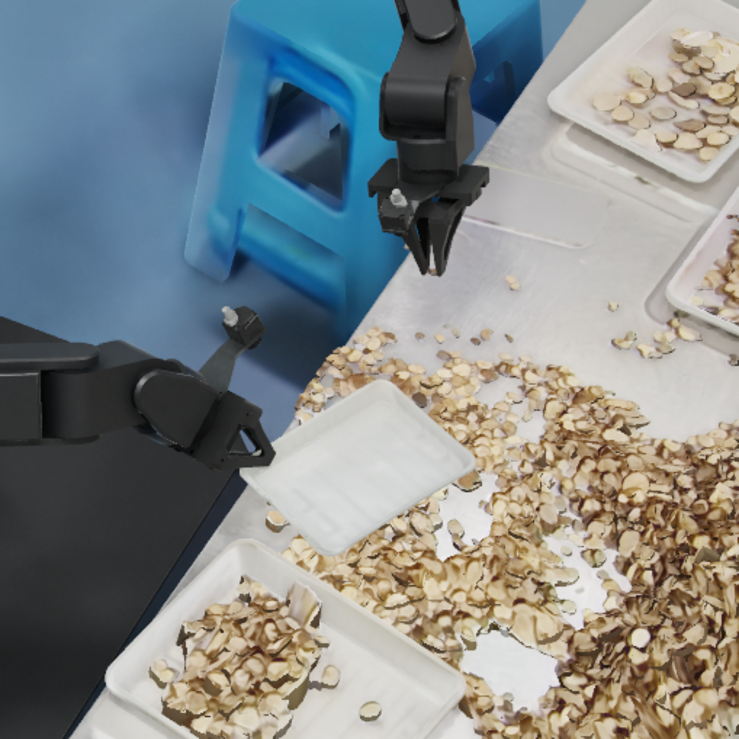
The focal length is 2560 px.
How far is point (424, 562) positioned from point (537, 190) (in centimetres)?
52.5

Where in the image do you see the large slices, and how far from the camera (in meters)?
[709,55], 2.829 meters

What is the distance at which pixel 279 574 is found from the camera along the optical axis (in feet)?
7.598

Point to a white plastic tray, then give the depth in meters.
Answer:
(352, 474), 2.317 meters

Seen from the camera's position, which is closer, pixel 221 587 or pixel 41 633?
pixel 221 587

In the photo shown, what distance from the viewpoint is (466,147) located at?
2.373 meters

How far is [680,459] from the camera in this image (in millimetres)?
2446

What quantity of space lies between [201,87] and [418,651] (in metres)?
1.809

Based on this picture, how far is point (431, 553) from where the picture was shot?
2342 millimetres

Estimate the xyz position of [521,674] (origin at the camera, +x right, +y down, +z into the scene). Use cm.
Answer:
(13.6, 27.2, 227.8)

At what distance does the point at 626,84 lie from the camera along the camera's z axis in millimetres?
2811

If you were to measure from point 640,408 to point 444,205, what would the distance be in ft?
0.979

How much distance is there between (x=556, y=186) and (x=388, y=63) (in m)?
0.631

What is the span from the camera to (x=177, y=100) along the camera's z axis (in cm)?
388.0

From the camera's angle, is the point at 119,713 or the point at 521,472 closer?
the point at 119,713

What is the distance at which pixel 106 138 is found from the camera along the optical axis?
12.523ft

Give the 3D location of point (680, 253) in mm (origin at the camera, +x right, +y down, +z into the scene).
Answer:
(321, -120, 2643)

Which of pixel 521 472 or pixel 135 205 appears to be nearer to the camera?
pixel 521 472

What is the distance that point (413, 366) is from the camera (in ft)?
8.253
